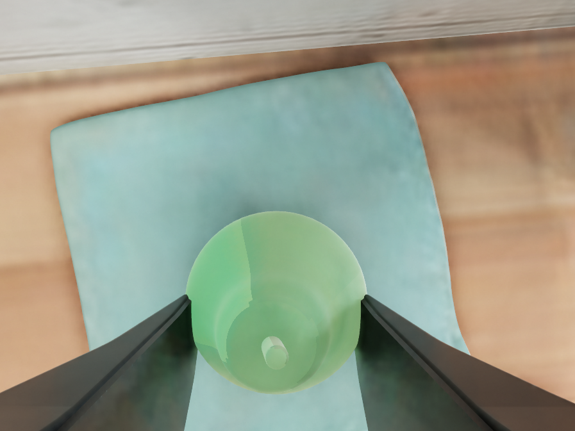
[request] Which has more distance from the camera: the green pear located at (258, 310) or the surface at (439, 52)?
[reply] In terms of distance to the camera, between the surface at (439, 52) and the green pear located at (258, 310) the larger belongs to the surface at (439, 52).
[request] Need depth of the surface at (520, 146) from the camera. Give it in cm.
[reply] The depth of the surface at (520, 146) is 15.1 cm.
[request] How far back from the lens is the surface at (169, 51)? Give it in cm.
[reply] From the viewpoint of this photo, the surface at (169, 51) is 13.8 cm away.
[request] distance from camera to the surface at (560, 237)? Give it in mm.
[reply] The camera is separated from the surface at (560, 237) by 153 mm.
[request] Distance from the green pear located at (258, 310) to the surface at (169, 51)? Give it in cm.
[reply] The segment joining the surface at (169, 51) and the green pear located at (258, 310) has a length of 8.7 cm.
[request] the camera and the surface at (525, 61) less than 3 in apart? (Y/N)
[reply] N
